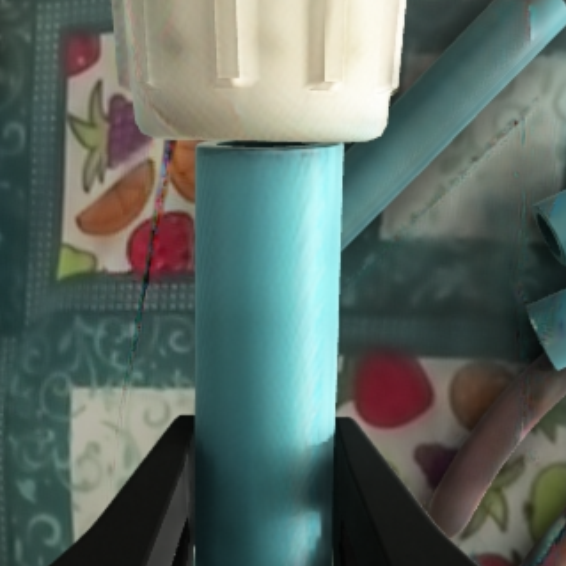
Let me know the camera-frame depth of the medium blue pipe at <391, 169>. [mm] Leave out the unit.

201

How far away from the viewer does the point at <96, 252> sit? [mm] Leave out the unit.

237

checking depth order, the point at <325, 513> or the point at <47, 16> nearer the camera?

point at <325, 513>

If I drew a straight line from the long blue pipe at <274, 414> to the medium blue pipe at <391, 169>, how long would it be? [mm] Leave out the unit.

125

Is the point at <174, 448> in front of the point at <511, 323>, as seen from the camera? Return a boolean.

true

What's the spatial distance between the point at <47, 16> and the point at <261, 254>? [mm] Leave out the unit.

182

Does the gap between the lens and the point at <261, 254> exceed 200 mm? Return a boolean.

false

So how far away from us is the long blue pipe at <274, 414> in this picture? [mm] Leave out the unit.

92

